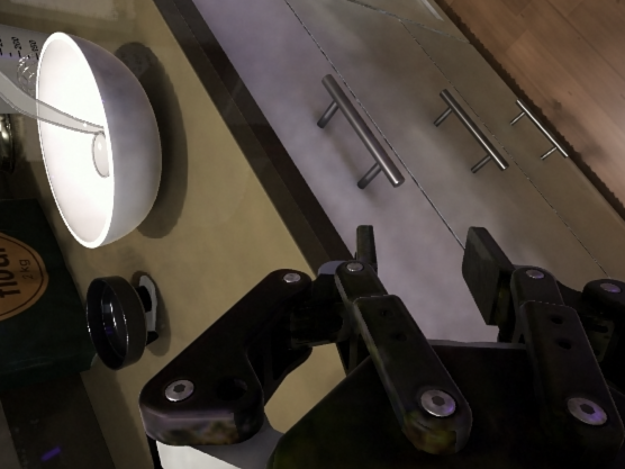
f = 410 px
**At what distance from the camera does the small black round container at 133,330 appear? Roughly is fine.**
15 inches

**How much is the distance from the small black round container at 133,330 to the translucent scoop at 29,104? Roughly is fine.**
8 inches

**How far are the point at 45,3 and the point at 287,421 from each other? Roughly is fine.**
21 inches

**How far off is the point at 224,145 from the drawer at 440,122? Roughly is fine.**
13 inches

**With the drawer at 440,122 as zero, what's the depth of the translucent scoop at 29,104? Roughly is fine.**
-8 inches

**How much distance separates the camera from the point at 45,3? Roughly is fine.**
20 inches

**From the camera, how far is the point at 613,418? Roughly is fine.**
3 inches

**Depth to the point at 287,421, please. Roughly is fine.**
12 inches

